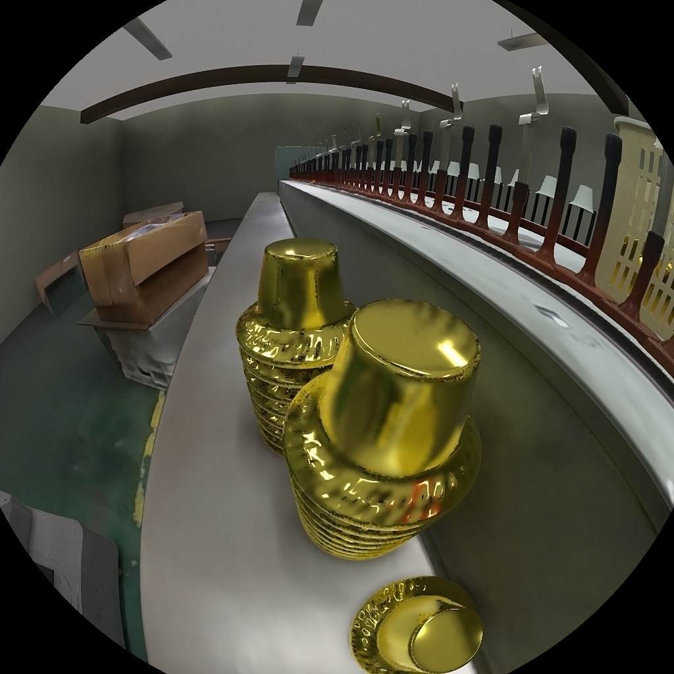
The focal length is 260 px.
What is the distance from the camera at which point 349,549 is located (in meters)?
0.124

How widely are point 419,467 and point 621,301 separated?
0.359 metres

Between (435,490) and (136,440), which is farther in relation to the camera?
(136,440)

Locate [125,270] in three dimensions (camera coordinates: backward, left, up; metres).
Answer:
(-0.727, 0.793, 0.248)

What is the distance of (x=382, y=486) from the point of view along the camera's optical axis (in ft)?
0.288

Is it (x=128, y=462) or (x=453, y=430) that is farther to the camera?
(x=128, y=462)

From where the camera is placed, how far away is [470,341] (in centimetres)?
8.4

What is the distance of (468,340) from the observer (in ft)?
0.277

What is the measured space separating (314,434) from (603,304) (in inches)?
8.77

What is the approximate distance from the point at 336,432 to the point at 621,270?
0.391 m

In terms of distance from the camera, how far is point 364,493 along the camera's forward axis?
87 millimetres

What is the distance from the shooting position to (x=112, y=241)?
85.6cm

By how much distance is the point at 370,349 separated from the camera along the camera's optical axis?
7.8 cm

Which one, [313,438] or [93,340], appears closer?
[313,438]

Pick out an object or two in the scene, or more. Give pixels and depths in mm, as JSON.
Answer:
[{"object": "brown cardboard box", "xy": [142, 279], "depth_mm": 714}, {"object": "gold cup", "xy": [393, 625], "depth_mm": 90}, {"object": "flat board", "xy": [95, 321], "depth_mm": 862}]

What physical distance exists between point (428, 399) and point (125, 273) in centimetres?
108.8

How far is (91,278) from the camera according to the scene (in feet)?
2.421

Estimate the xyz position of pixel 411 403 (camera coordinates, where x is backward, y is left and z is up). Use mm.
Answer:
(-74, -22, -20)
